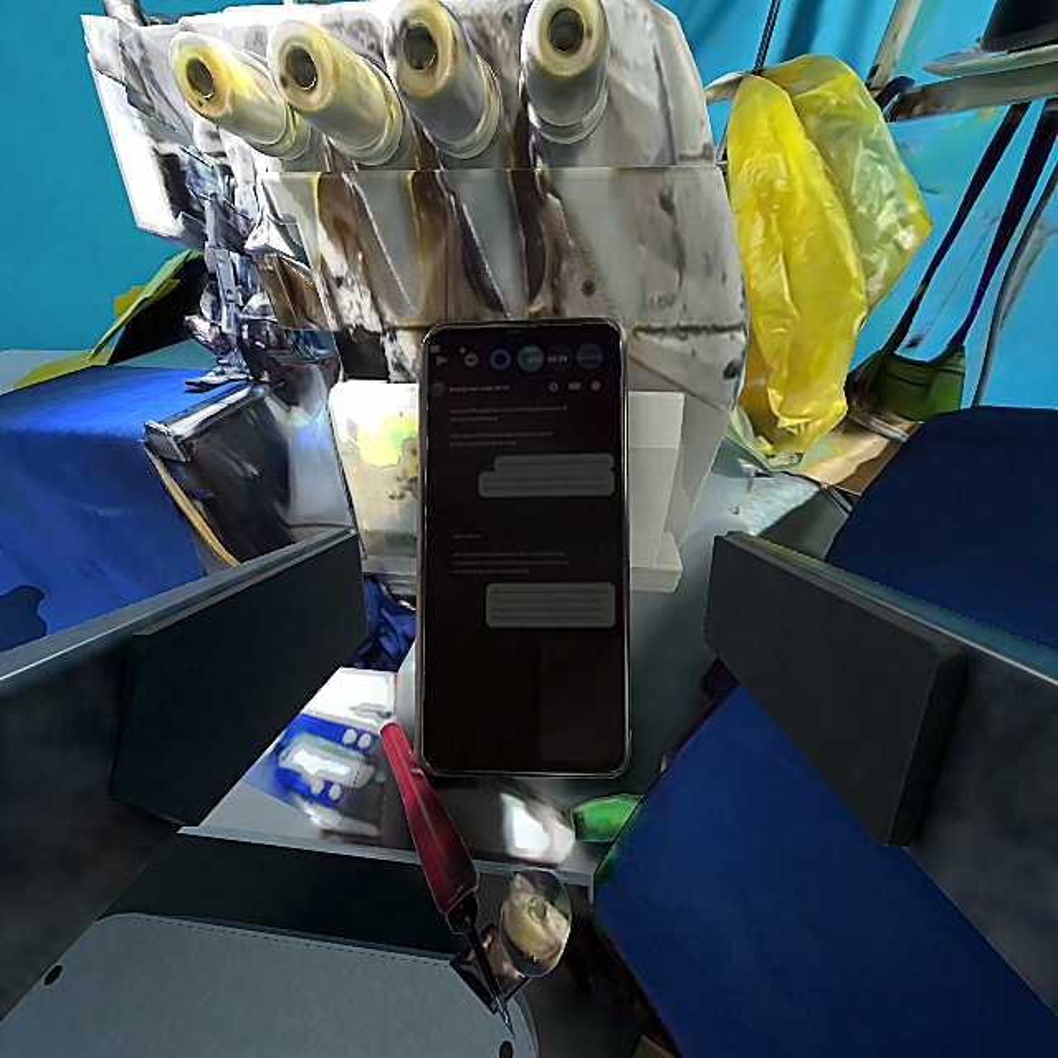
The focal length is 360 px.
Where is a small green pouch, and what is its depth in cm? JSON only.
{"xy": [901, 399], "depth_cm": 33.0}
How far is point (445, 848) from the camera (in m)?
0.107
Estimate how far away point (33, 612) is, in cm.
15.8
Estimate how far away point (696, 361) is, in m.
0.142
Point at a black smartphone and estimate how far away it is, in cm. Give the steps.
Position in the image: (549, 488)
Opposite edges: (522, 319), (522, 776)
Apparent size = 776 - 319 = 457 px
Real size ≈ 16.2 cm
Distance from the camera = focal length · real size / apparent size = 360 · 16.2 / 457 = 12.8 cm
